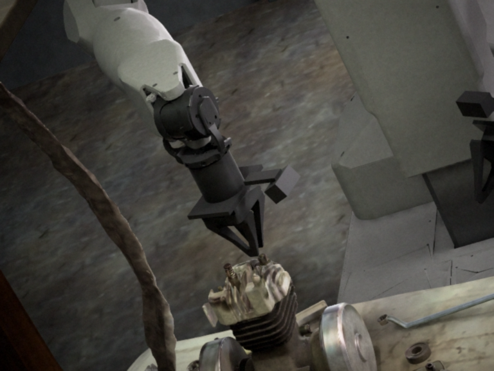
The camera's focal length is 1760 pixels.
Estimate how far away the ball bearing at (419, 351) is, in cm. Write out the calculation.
Physical size ≈ 3.5 cm
Endpoints: (406, 358), (429, 347)
Size in pixels = √((429 - 406)² + (358 - 347)²) = 25 px
Distance = focal length × physical size / size in pixels = 1760 × 3.5 / 25 = 246.4 cm
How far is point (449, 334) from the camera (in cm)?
238.7
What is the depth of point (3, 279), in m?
1.858
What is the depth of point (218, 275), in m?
3.456
